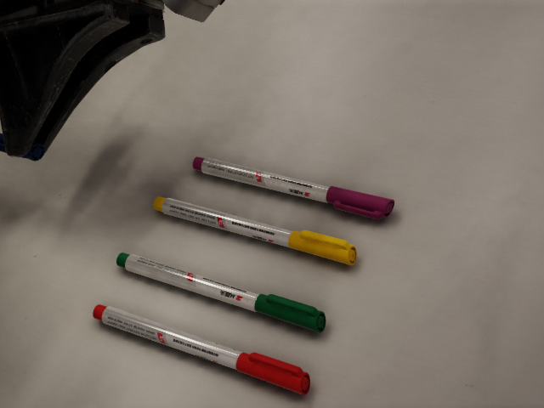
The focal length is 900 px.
The camera depth at point (70, 327) is 22 in.
The camera is separated from the green pen cap at (314, 317) by 20 in.
The distance from the camera to the white pen at (137, 263) is 22 in.
